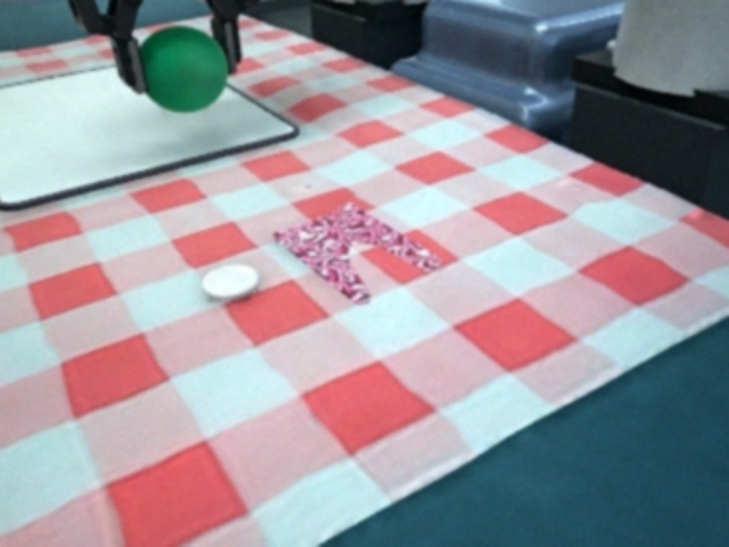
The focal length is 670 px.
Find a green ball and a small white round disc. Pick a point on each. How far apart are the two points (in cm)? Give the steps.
Green ball: pixel (196, 81), depth ~ 45.9 cm
Small white round disc: pixel (231, 276), depth ~ 34.4 cm
Gap across the image ~ 13.9 cm
Depth gap = 45.9 - 34.4 = 11.5 cm
Straight-line distance = sqrt(gap across the image**2 + depth gap**2) = sqrt(13.9**2 + 11.5**2) = 18.0 cm
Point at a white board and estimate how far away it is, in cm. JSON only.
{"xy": [83, 138], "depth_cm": 53.6}
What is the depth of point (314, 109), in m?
0.568
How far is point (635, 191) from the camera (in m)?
0.413
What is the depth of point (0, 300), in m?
0.350
